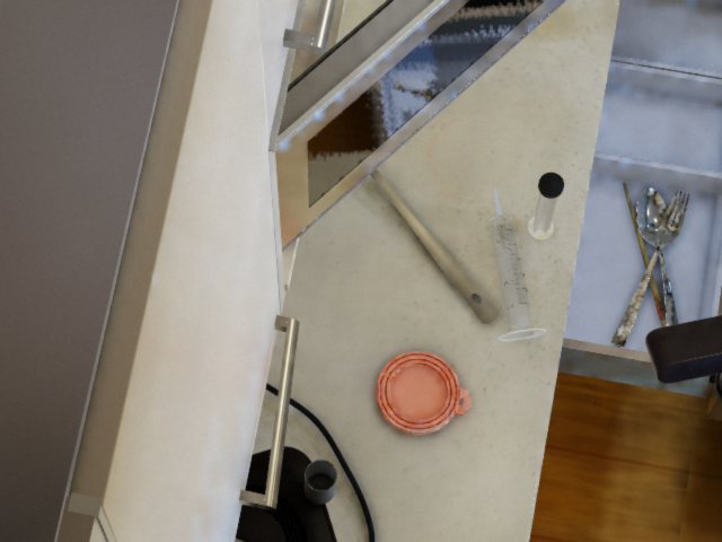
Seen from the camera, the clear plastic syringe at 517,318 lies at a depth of 9.1 feet.
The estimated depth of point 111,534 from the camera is 4.5 feet.
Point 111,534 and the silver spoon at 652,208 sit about 5.7 feet from each other.
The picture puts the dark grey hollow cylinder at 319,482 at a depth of 7.8 feet.
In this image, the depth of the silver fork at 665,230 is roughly 9.8 feet.
